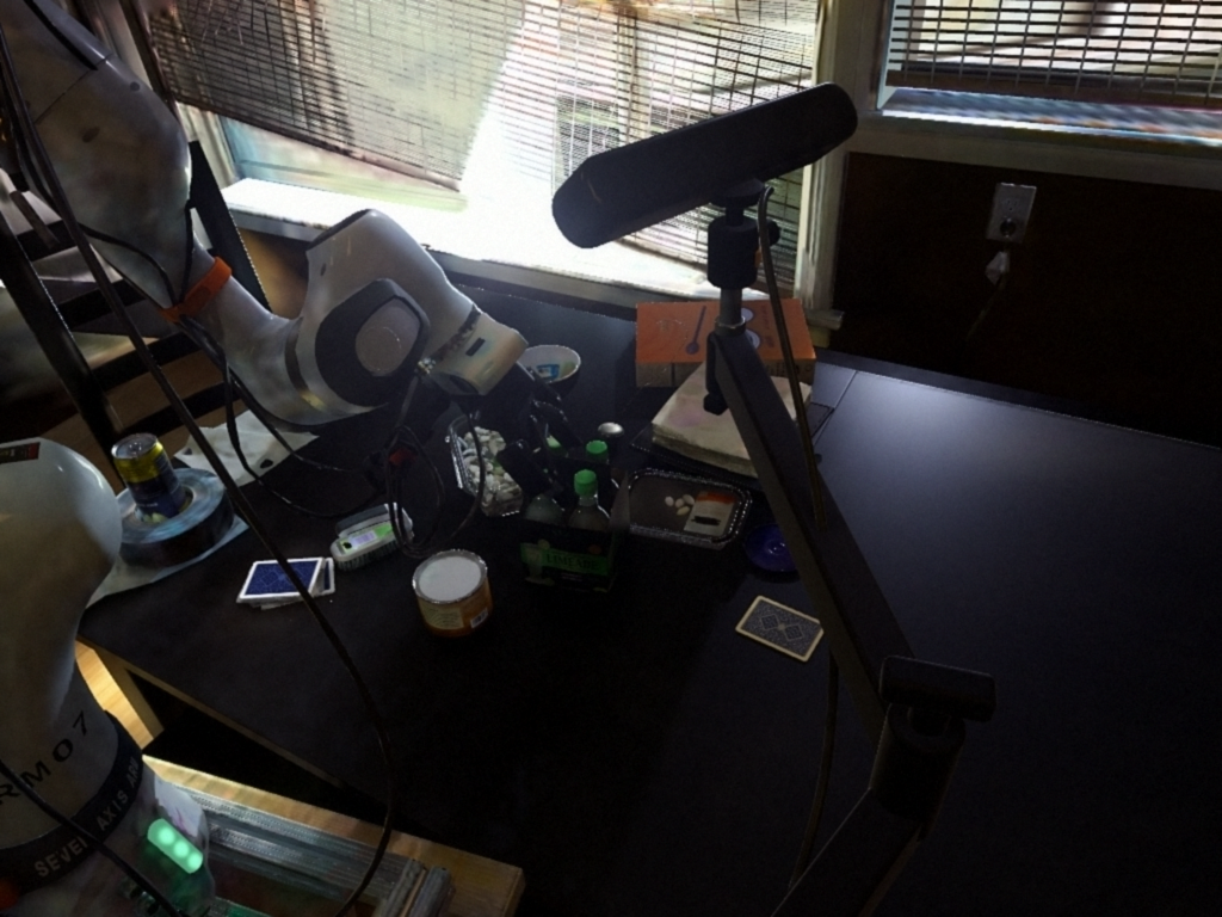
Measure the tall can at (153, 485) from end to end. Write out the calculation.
Real size ≈ 11.8 cm
Edges: (129, 435), (170, 518)
Apparent size = √((170 - 129)² + (518 - 435)²) = 93 px
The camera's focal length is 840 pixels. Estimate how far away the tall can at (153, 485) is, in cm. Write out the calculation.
Depth = focal length × real size / apparent size = 840 × 11.8 / 93 = 106.6 cm
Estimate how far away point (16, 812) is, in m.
0.542
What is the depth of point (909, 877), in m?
0.749
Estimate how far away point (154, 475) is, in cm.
108.1
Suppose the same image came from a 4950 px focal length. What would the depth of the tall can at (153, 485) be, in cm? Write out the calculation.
Depth = focal length × real size / apparent size = 4950 × 11.8 / 93 = 628.1 cm
